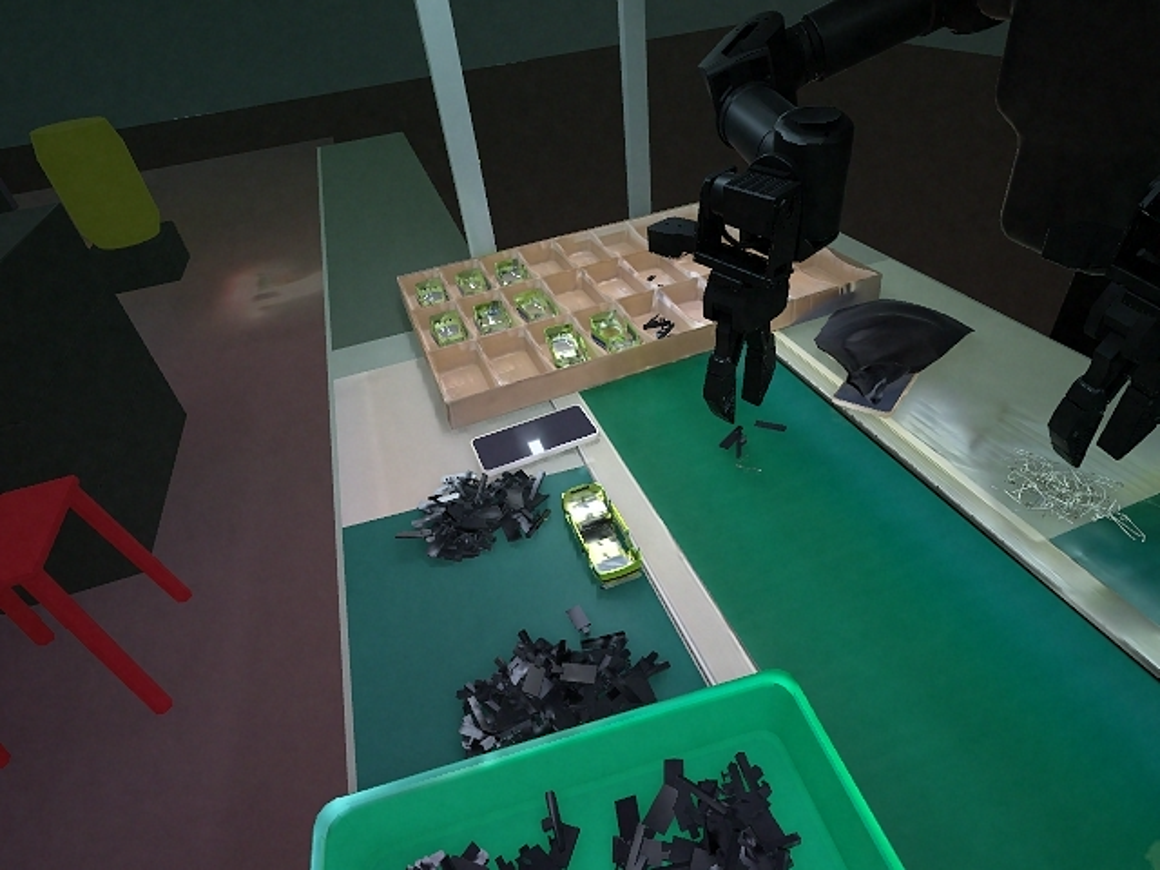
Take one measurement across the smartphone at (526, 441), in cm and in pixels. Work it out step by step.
Physical span ≈ 15.9 cm
Opposite edges: (476, 459), (590, 419)
Apparent span = √((590 − 476)² + (459 − 419)²) = 121 px
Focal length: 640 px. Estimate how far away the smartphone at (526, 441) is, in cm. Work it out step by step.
Distance from the camera = focal length × physical span / apparent span = 640 × 15.9 / 121 = 84.1 cm
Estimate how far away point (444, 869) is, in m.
0.445
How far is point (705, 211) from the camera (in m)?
0.656
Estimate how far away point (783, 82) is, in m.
0.812
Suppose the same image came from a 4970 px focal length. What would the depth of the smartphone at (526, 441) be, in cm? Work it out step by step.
Distance from the camera = focal length × physical span / apparent span = 4970 × 15.9 / 121 = 653.1 cm
